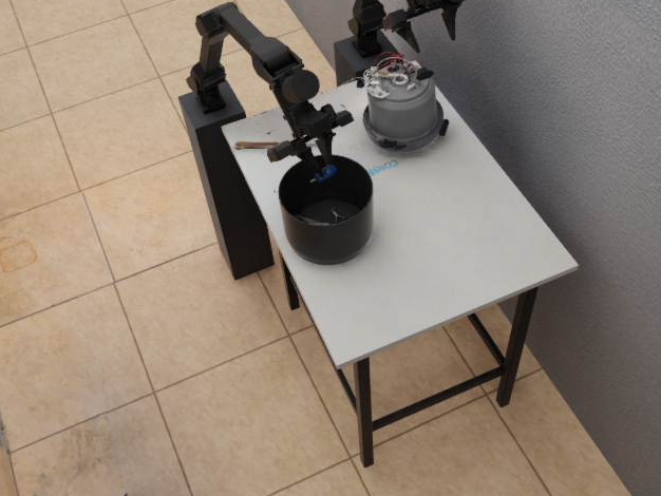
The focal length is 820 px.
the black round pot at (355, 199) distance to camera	6.2 ft
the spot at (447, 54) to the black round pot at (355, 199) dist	1.9 ft
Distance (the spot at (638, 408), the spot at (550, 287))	1.2 ft
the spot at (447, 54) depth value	7.3 ft
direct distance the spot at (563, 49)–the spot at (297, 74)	1.9 ft
